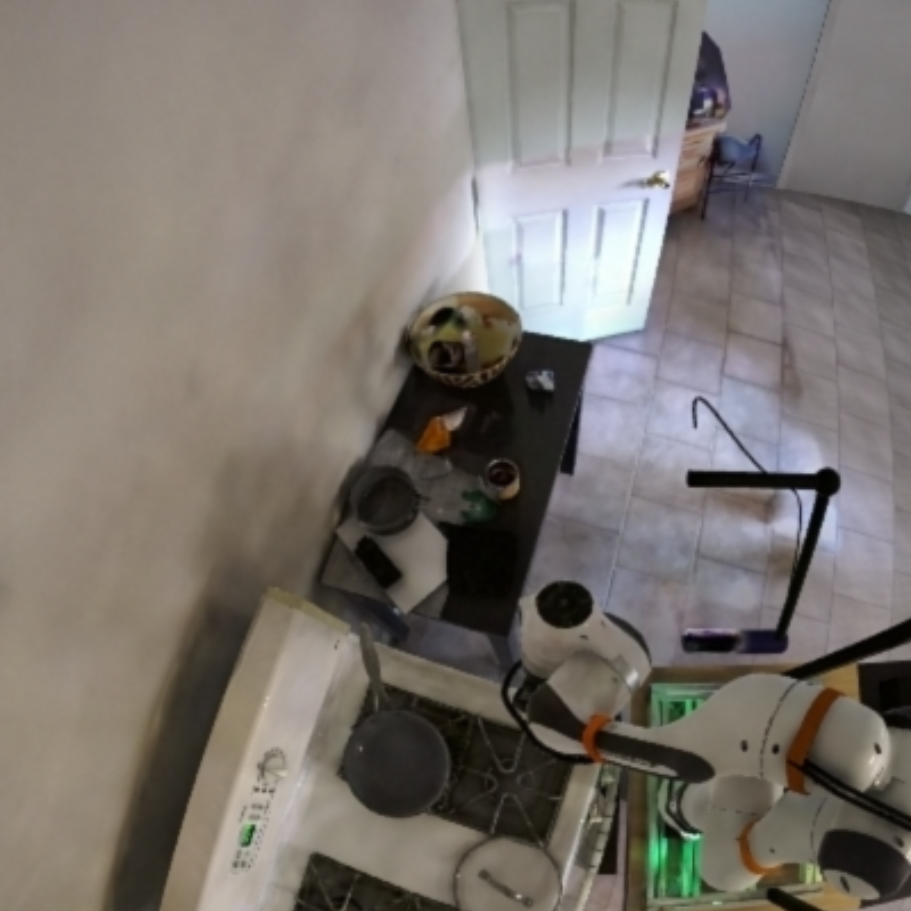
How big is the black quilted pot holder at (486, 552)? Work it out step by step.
Actual size: about 17.2 cm
Opposite edges: (470, 596), (480, 528)
Size in the image = sqrt((480 - 470)^2 + (596 - 528)^2) = 69 px
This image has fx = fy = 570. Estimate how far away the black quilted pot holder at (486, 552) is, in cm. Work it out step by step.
Distance from the camera = focal length * actual size / size in the image = 570 * 17.2 / 69 = 142.1 cm
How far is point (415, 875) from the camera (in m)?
0.96
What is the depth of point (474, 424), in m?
1.54
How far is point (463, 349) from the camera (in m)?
1.54
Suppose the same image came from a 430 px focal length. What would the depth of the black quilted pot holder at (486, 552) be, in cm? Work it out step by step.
Distance from the camera = focal length * actual size / size in the image = 430 * 17.2 / 69 = 107.2 cm
